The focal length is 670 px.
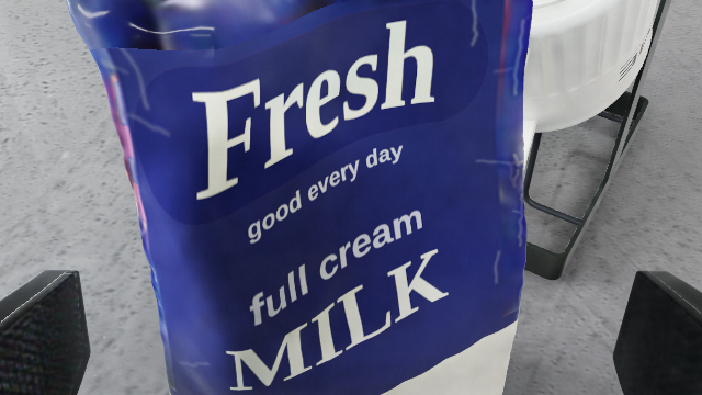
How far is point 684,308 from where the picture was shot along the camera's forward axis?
103mm

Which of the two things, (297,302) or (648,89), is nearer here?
(297,302)

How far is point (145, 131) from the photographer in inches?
2.94

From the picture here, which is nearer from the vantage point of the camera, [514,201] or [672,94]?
[514,201]

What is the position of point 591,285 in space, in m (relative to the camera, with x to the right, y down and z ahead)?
(0.097, 0.036, 0.271)

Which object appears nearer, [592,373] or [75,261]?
[592,373]

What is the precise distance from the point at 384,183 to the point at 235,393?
0.04 meters

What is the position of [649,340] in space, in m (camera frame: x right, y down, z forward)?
(0.050, 0.024, 0.113)

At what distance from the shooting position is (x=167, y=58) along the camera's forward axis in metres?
0.07

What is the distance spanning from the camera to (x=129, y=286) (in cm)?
26.9

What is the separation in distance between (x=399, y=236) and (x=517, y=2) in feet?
0.13

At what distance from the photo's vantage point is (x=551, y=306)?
0.862 ft

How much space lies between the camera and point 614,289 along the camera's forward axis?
0.884ft

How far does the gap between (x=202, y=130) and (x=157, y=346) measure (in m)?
0.19

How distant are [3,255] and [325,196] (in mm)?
238

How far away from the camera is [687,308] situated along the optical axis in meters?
0.10

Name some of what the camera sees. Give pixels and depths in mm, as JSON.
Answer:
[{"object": "black cup rack", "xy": [631, 104], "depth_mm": 269}]

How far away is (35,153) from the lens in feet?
1.08
